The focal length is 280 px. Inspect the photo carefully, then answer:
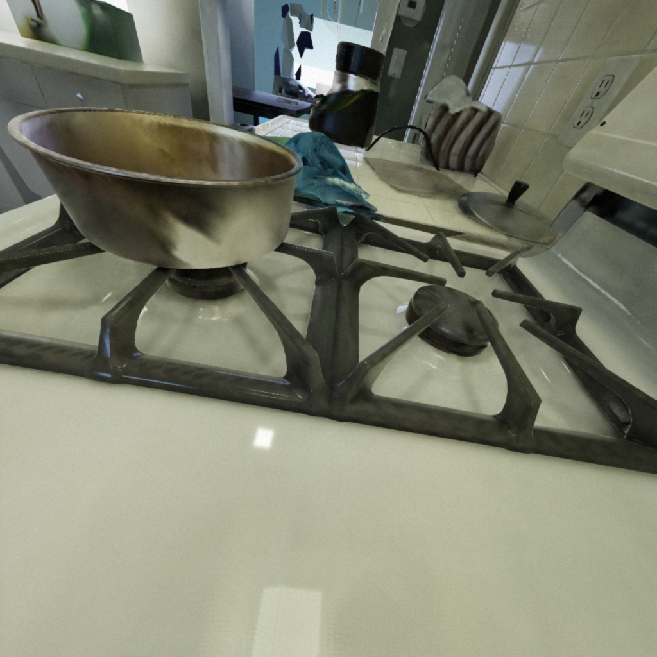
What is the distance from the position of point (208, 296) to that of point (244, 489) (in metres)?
0.16

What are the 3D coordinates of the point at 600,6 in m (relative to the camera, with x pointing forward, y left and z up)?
(0.474, -0.469, 0.556)

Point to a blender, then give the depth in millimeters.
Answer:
[332, 115], 684 millimeters

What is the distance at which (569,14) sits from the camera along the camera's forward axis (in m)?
0.54

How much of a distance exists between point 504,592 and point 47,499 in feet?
0.59

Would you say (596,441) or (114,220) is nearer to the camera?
(114,220)

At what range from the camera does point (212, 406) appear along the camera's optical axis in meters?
0.14

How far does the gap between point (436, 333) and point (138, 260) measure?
221mm

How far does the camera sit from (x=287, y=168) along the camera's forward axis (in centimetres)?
22.6

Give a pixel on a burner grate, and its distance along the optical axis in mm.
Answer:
[527,438], 155 mm

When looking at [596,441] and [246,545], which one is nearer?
[246,545]

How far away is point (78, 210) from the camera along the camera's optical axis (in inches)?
5.76

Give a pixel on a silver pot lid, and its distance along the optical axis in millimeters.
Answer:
(510,213), 427 millimeters

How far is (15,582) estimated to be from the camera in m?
0.09

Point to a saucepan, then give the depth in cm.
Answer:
(163, 213), 14.1 cm

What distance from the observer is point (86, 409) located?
129 millimetres

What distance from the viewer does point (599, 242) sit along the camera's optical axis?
321 millimetres

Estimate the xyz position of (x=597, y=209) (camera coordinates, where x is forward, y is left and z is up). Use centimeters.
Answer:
(33.3, -32.6, 14.4)

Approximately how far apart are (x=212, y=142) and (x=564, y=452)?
1.146 ft

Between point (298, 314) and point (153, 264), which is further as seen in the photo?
point (298, 314)

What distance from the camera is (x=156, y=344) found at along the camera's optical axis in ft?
0.65
